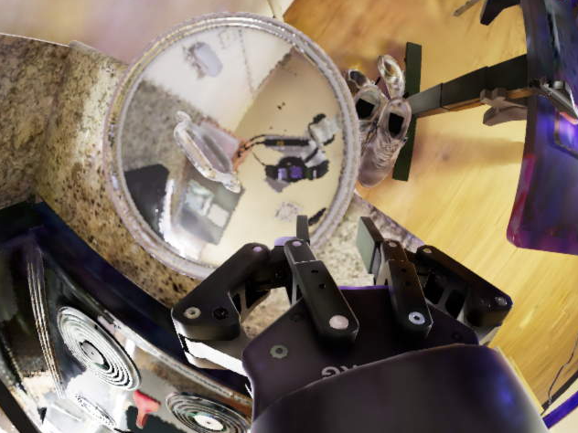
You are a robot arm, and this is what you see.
1. Find the difference in distance from the camera, the red utensil at (144, 406) versus the pot lid at (189, 121). In cm, please. No need to be exact.
10
2. Does the spot at (383, 248) lie farther from the camera than the sneaker at (377, 158)?
nope
3. Straight-line distance, the pot lid at (189, 121) to the red utensil at (144, 406)? In cm, please. No need to be exact.
51
4. Okay, how far behind the spot at (267, 277) does the spot at (204, 130) sit? In cm, please. No need to be exact.
13
5. At what distance from the camera does the spot at (242, 231) appear? In cm, please. No need to be exact.
28
6. Is the spot at (326, 195) or the spot at (434, 255) the nearer one?
spot at (434, 255)
